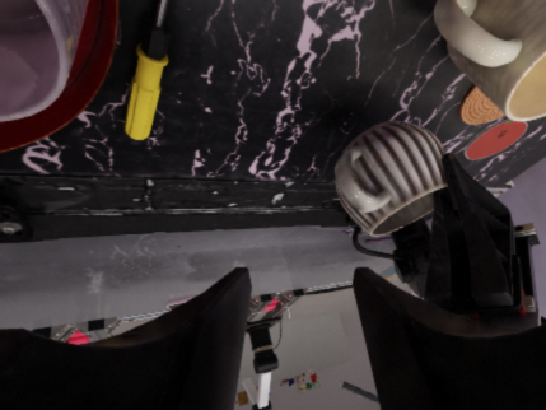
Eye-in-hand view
the yellow screwdriver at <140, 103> approach depth from the fingertips - 147 millimeters
closer to TCP (the red coaster at <504, 131>/the grey white ribbed cup at <401, 182>) - The grey white ribbed cup
tool tip to the point at <4, 61> - 189 millimeters
the point at <416, 185> distance from lens - 242 millimeters
side offset from the jaws to the yellow screwdriver - 119 millimeters left
the point at <111, 18> offset from gripper (L/R) - 108 millimeters left
